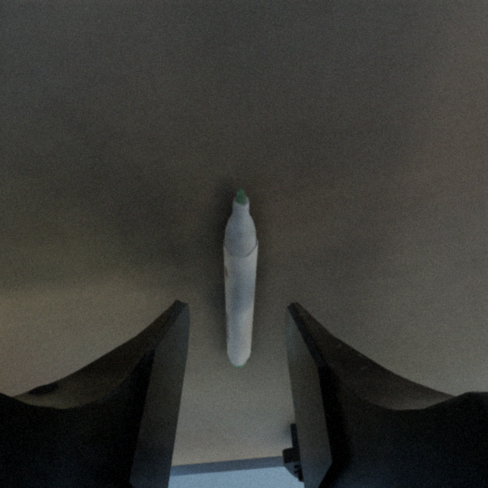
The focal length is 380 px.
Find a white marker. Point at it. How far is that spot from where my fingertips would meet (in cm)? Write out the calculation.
Where the fingertips would meet: pixel (235, 299), depth ≈ 14.3 cm
White marker: pixel (240, 335), depth ≈ 17.0 cm
Forward = object depth - fingertip depth = 17.0 - 14.3 = 2.7 cm
Right of the fingertips ≈ 0.2 cm
Down from the fingertips ≈ 2.0 cm
Total distance = sqrt(forward^2 + right^2 + down^2) = sqrt(2.7^2 + 0.2^2 + 2.0^2) = 3.4 cm
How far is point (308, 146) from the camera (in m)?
0.110
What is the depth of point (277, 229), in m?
0.136
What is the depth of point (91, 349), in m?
0.203
